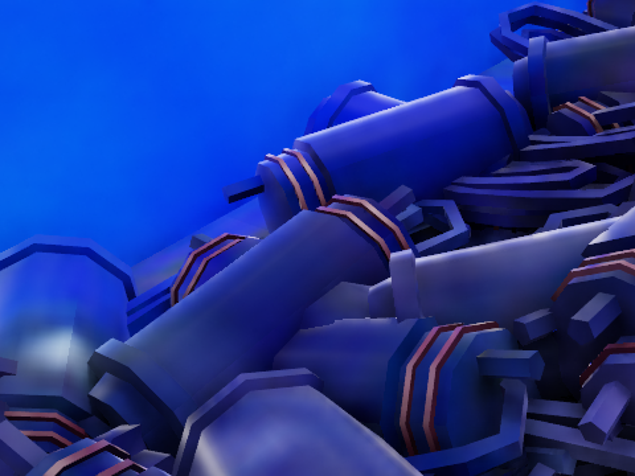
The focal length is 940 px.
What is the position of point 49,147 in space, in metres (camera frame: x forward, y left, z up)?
(0.294, 0.083, 0.028)

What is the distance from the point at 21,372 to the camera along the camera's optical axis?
0.687 feet

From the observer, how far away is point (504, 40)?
365 millimetres

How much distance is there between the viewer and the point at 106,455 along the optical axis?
16.9 centimetres

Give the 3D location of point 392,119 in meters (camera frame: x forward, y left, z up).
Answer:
(0.292, -0.023, 0.037)

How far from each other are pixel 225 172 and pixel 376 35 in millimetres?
87

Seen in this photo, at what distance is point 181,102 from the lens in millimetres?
321

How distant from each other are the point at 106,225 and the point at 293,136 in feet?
0.269

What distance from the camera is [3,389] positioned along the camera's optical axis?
0.203 metres

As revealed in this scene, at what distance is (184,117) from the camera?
12.73 inches

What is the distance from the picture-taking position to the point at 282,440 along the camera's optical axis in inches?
6.53

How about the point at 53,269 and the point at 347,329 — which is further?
the point at 53,269

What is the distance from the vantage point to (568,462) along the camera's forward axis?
0.601ft

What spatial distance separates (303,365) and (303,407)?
0.079ft

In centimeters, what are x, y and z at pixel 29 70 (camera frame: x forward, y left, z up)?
(28.4, 8.6, 5.0)

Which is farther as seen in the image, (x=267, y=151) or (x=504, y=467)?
(x=267, y=151)

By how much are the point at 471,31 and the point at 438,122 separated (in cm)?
13.2

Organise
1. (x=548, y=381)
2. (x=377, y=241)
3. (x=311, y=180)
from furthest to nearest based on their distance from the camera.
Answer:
1. (x=311, y=180)
2. (x=377, y=241)
3. (x=548, y=381)

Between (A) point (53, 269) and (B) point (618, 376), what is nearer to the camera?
(B) point (618, 376)

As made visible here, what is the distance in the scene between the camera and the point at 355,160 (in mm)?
281

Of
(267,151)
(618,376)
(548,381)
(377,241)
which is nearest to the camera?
(618,376)

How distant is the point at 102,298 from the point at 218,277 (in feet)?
0.125

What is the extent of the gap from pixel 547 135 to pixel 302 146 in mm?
81
